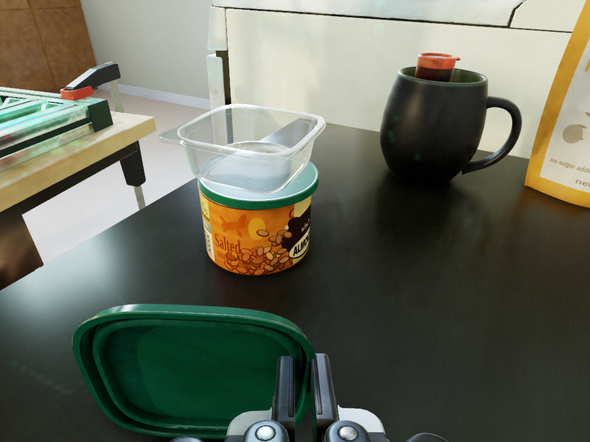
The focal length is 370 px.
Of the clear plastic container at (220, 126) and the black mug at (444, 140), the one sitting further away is the black mug.
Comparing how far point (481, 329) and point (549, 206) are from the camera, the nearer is point (481, 329).
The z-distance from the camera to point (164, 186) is 194.6 cm.
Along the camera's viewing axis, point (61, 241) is 152.0 cm out.
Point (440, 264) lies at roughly 28.9 cm from the camera.
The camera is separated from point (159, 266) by 28.0 cm.
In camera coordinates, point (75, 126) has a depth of 52.4 cm.
